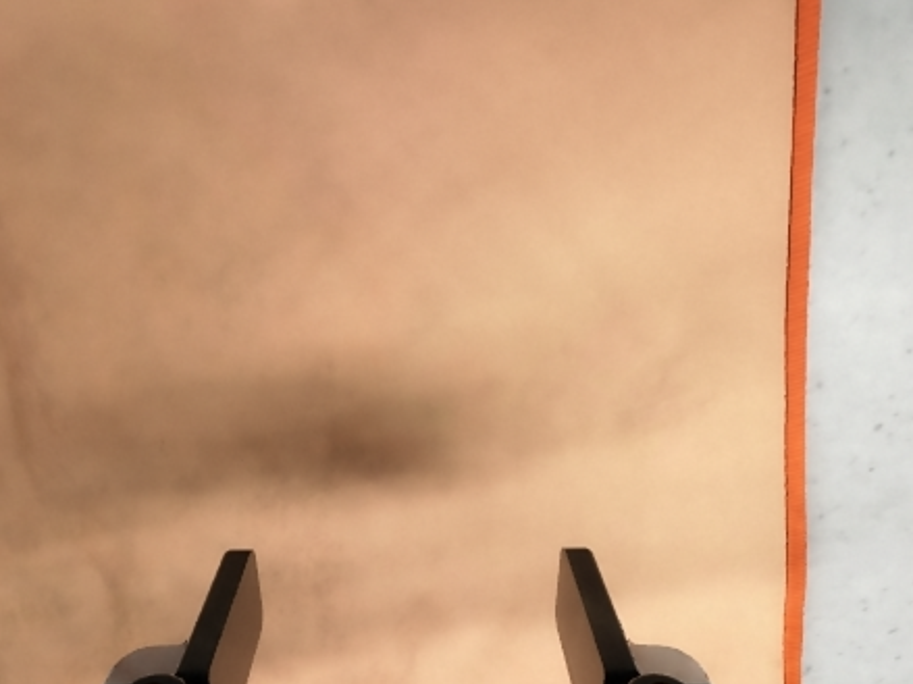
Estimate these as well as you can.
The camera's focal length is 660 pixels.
1. For the fingers to point straight at the spot at pixel (412, 356), how much horizontal and vertical travel is needed?
0.001 metres right, then 0.038 metres up
2. how far till the fingertips are even with the spot at pixel (113, 80)
0.048 metres
3. For alignment with the spot at pixel (113, 80), is a left correction of the hand required?
Yep
4. Lateral offset, tool tip to the spot at pixel (221, 152)?
0.046 metres left
